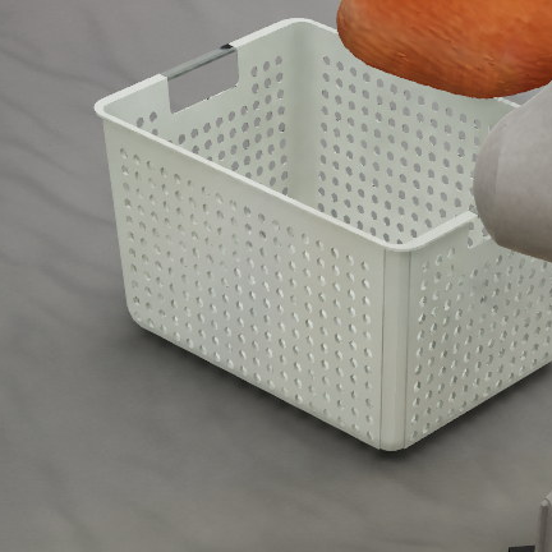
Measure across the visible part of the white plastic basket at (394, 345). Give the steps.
True span ≈ 30.4 cm
Edge pixels: (127, 309), (469, 190)
Apparent span = √((469 - 127)² + (309 - 190)²) = 362 px
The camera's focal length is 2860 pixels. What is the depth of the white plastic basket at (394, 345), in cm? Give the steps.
Depth = focal length · true span / apparent span = 2860 · 30.4 / 362 = 240.2 cm
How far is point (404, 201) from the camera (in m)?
2.47
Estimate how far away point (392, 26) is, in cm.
217.0
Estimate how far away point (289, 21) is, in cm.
247.6
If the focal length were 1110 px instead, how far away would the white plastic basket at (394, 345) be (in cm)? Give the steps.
Depth = focal length · true span / apparent span = 1110 · 30.4 / 362 = 93.2 cm
